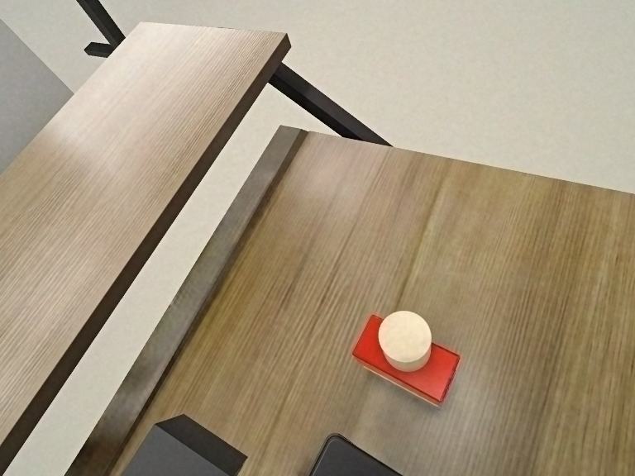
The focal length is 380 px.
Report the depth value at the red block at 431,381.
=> ~229 mm
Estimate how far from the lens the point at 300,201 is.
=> ~429 mm
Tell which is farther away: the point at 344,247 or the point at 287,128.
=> The point at 287,128
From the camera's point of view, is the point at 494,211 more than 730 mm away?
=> No
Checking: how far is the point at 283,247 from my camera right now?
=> ~405 mm
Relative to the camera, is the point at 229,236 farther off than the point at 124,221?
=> Yes
